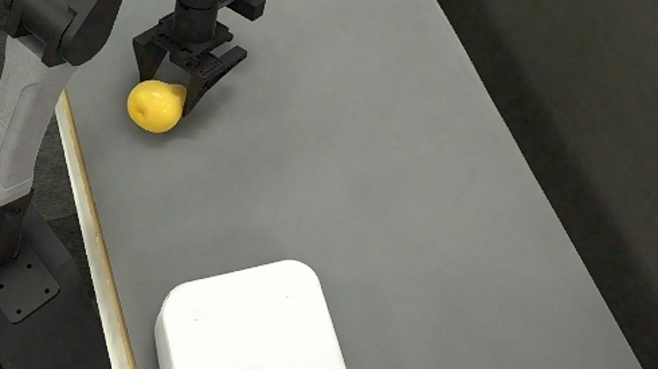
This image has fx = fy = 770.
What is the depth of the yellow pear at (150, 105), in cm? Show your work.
Actual size ≈ 7.5 cm
Endpoints: (127, 101), (182, 111)
Size in pixels = √((182 - 127)² + (111 - 101)²) = 56 px
Distance from the camera = focal length · actual size / size in pixels = 770 · 7.5 / 56 = 103.1 cm
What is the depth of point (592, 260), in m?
1.282
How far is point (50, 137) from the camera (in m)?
1.924
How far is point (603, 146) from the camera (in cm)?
118.1
